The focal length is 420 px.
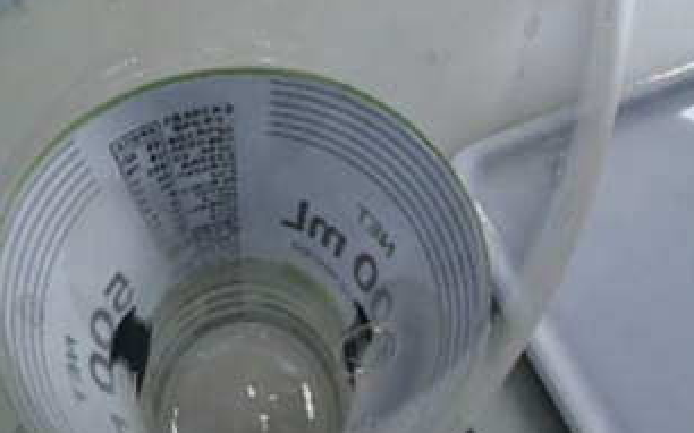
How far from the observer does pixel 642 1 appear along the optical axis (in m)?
0.301

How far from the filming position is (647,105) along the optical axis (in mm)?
274

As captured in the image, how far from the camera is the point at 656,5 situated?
0.300m

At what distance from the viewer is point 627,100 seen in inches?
10.49

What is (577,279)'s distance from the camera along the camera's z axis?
0.249 meters

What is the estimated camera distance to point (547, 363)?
0.229 m

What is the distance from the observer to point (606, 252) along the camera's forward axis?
25.4 cm

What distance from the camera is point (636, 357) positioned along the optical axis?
242 millimetres
